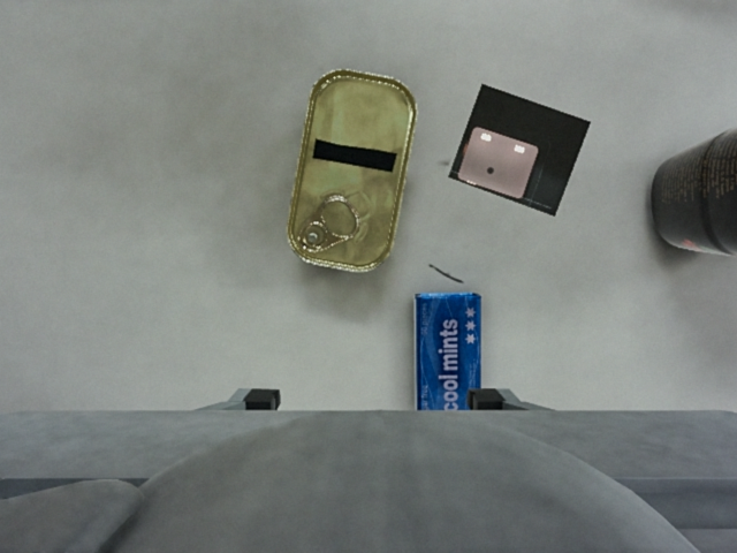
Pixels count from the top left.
camera-to-tin located at (364, 183) distance ... 25.1 cm
camera depth of the point at (592, 328) ... 30.3 cm
3D dist the tin located at (364, 183) to the point at (412, 351) ... 11.4 cm
Euclidean distance the point at (554, 21) to the point at (247, 184) ... 21.0 cm
estimated depth of the point at (346, 393) ... 30.7 cm
Distance (the point at (74, 396), the point at (346, 393)) ... 17.2 cm
Euclidean distance the point at (592, 328) to the point at (395, 267) ... 12.9 cm
camera depth of the point at (247, 184) ... 29.9 cm
